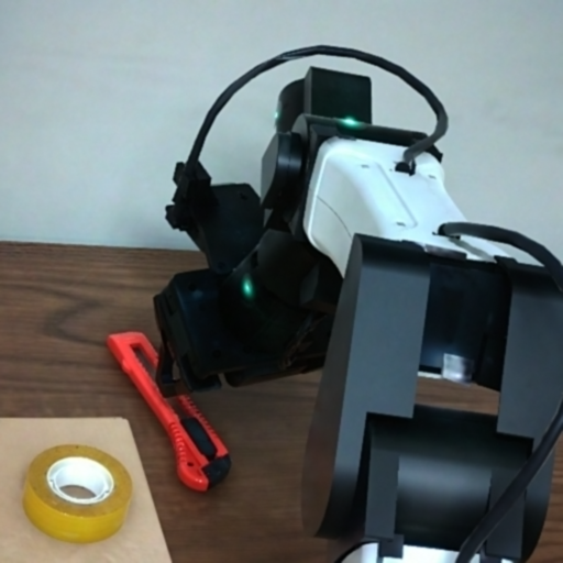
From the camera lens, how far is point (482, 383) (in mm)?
787

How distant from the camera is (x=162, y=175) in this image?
4.297 feet

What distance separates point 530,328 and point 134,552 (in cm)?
29.0

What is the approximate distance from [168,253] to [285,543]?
0.291 m

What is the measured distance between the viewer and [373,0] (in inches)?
49.61

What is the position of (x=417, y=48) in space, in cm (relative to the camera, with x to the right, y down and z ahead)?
(9.5, -16.2, 129.4)

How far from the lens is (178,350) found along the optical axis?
1103mm

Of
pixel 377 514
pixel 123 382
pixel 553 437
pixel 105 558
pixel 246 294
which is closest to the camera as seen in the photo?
pixel 553 437

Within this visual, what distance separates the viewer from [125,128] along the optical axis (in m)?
1.277

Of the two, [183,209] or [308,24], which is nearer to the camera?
[183,209]

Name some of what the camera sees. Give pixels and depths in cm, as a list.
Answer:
- red box cutter (124, 346): 123.0 cm

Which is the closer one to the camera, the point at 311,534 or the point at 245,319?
the point at 311,534

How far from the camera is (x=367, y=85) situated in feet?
3.474

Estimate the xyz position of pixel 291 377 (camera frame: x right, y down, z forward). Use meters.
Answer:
(0.007, 0.066, 1.266)

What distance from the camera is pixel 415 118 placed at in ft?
4.366

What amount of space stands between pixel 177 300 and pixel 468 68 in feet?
1.105

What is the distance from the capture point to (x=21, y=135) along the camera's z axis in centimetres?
126.1

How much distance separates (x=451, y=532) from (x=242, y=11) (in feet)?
1.886
